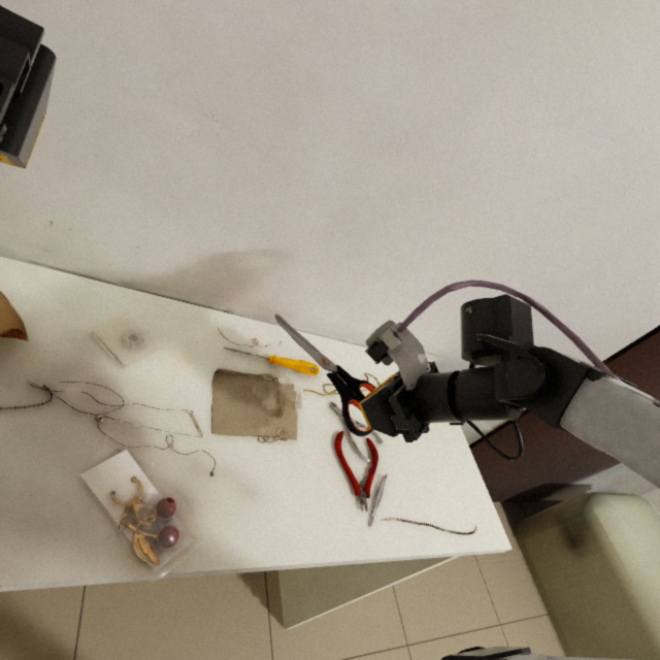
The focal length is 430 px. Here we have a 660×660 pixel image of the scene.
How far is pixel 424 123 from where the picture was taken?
516mm

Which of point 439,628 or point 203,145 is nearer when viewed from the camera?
point 203,145

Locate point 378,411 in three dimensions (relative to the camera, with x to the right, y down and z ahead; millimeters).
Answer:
(59, 99, 522)

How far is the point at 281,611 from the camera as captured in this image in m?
1.170

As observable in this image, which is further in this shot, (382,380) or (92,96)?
(382,380)

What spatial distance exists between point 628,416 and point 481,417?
0.144 m

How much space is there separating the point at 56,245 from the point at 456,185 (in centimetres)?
53.0

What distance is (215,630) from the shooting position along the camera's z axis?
3.478ft

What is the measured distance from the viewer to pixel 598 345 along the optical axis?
1028 mm

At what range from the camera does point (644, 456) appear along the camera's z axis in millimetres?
311

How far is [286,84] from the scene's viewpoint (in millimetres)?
454

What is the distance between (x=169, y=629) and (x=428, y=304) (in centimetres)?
102.6

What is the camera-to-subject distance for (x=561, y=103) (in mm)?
531

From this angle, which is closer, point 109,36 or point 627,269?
point 109,36

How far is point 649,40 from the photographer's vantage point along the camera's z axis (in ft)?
1.614

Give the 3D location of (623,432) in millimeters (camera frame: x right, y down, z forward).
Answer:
(219, 77, 323)

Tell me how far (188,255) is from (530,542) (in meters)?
1.867
